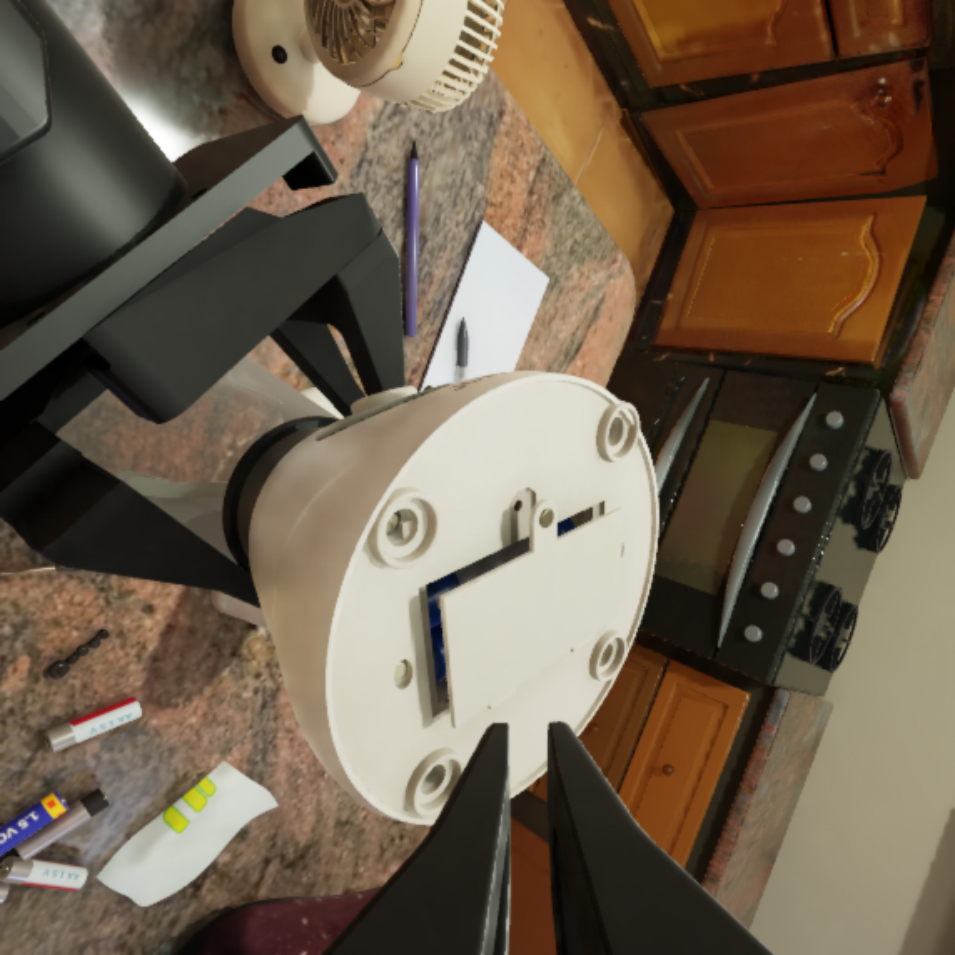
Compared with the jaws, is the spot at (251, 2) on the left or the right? With the gripper as reference, the spot at (251, 2) sits to the left.
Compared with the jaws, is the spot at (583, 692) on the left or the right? With the gripper as reference, the spot at (583, 692) sits to the right.
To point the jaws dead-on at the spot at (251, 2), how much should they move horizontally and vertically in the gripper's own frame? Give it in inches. The sideways and vertical offset from the gripper's axis to the spot at (251, 2) is 5.5in left and 7.3in up.
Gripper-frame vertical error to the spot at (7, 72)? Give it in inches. The TCP, moving up or down in the gripper's frame to center on the spot at (7, 72), needs to go 3.9in up.
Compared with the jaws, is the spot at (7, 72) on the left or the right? With the gripper as reference, the spot at (7, 72) sits to the left.
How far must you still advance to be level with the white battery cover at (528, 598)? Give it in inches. For the fingertips to be even with the white battery cover at (528, 598), the arm must advance 1.6in.
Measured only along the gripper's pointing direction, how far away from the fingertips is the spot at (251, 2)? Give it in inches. To be level with the spot at (251, 2), the gripper must still advance 14.5in.
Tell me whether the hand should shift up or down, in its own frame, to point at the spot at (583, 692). In the end effector's frame, pointing straight at the spot at (583, 692) requires the gripper to move down.
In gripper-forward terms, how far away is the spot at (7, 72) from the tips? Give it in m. The fingertips would draw even with the spot at (7, 72) after a forward move of 0.047m.
